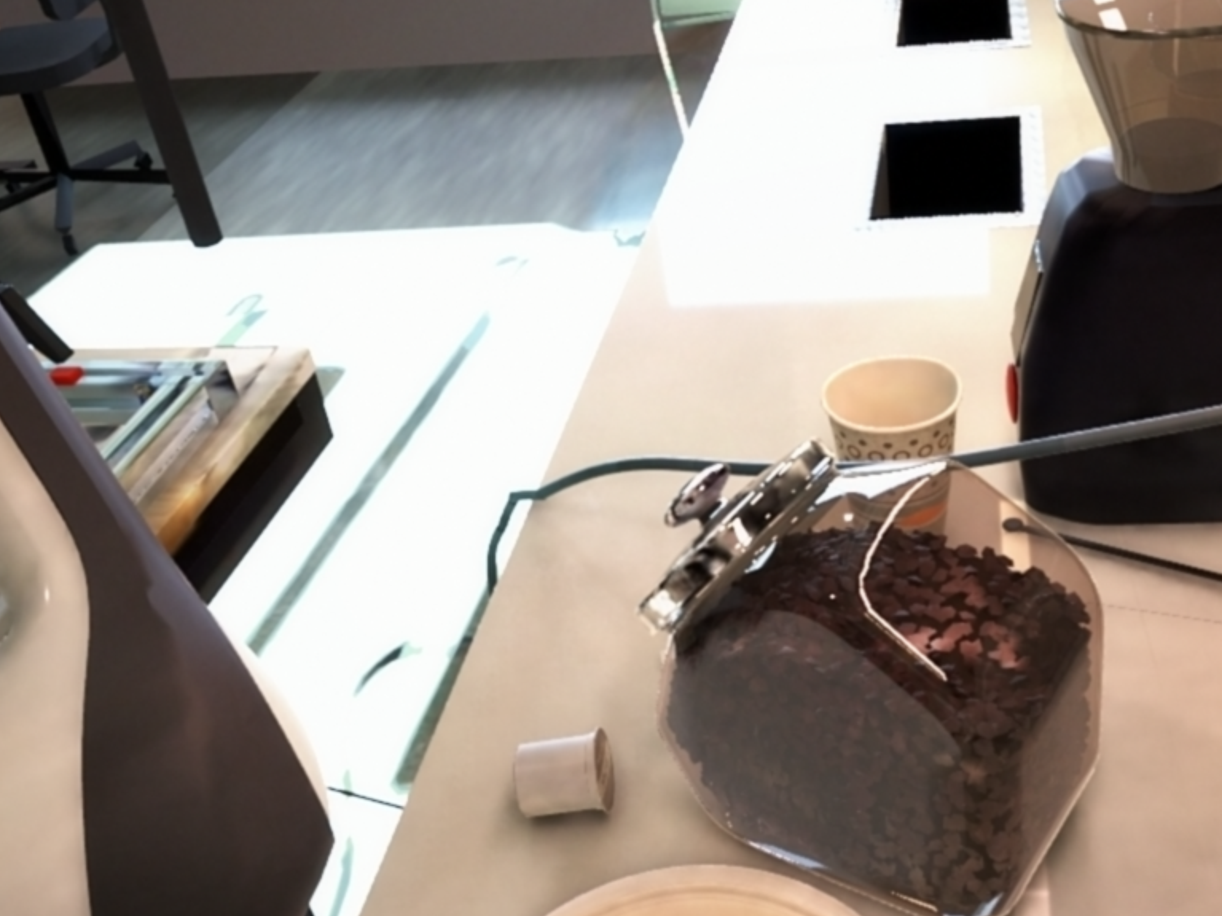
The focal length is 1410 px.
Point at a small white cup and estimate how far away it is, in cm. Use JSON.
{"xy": [564, 768], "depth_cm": 74.3}
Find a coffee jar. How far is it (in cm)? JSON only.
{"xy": [916, 708], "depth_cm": 59.9}
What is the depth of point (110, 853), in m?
0.308
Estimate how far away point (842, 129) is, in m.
1.568
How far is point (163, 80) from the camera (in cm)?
138.7
